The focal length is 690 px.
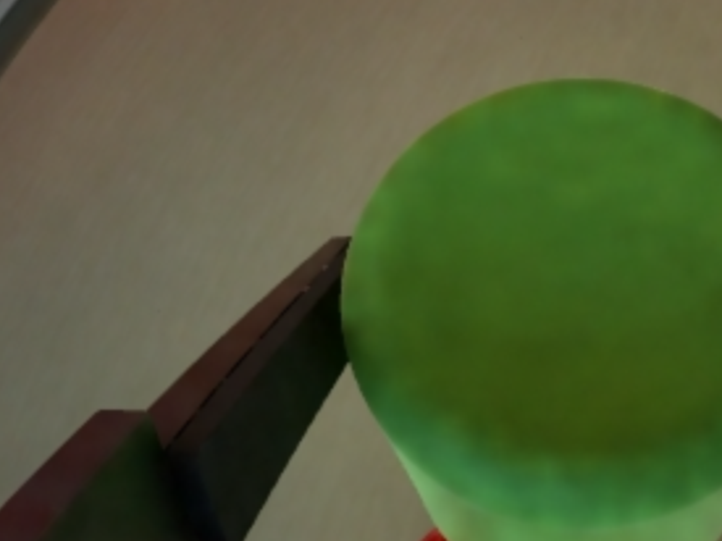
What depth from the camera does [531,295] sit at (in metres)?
0.070

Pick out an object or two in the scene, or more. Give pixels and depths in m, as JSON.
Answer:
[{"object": "green plastic cup", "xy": [565, 368], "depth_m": 0.066}]

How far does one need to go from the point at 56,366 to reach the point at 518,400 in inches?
13.12

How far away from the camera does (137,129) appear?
39.6cm

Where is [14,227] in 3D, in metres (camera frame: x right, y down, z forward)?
(-0.218, -0.033, 0.401)

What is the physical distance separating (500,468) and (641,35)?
32.1 cm

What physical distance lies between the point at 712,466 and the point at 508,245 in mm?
32

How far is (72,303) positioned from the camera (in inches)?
14.10

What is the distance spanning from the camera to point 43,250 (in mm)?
383

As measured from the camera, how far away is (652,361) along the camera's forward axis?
0.063 m

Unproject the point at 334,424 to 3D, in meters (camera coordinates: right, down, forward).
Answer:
(-0.012, 0.063, 0.283)

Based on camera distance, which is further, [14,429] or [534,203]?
[14,429]

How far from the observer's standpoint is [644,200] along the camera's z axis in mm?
71

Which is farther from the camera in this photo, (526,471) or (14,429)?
(14,429)

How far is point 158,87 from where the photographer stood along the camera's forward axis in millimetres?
407

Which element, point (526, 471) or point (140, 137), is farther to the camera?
point (140, 137)

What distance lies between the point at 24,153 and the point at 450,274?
17.05 inches

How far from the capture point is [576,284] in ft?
0.227
